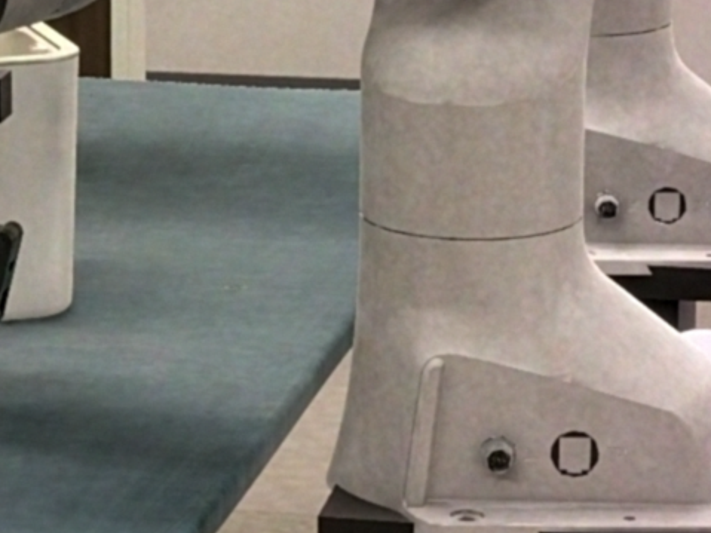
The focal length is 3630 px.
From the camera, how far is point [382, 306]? 1.78m.
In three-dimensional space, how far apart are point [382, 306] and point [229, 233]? About 0.59m, straight-line.
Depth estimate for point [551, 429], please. 1.76m, roughly.
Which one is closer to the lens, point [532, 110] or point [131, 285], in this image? Point [532, 110] is the nearer one.
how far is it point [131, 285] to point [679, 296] It comes to 0.34m.
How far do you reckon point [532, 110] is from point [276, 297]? Around 0.50m.
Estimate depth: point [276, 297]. Maybe 2.22m.
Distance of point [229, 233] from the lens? I'd say 2.37m.
